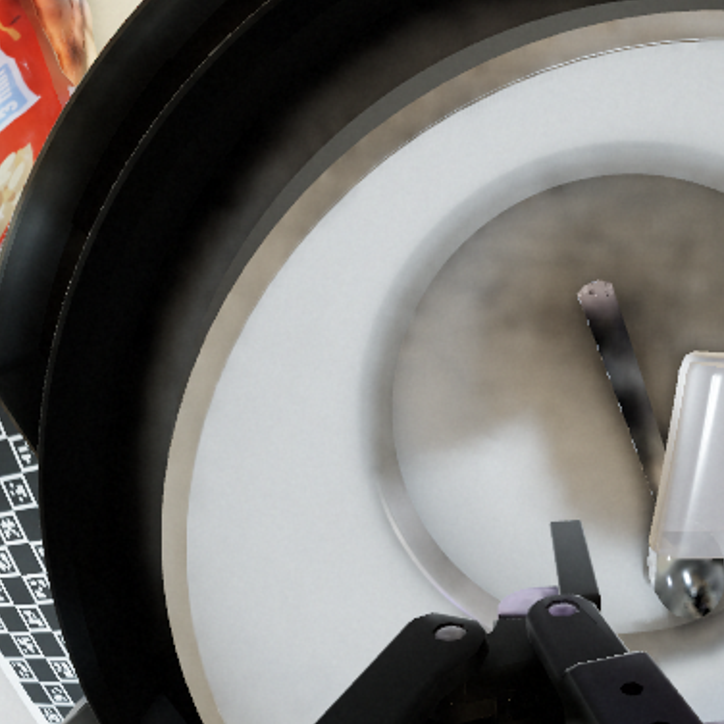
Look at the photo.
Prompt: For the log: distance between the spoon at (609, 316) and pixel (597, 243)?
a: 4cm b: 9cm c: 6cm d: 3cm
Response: d

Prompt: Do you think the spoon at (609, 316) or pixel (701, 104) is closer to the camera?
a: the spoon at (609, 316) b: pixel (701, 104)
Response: b

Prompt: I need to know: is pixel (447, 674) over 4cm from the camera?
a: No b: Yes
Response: b

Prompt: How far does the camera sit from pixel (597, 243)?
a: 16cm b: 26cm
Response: b

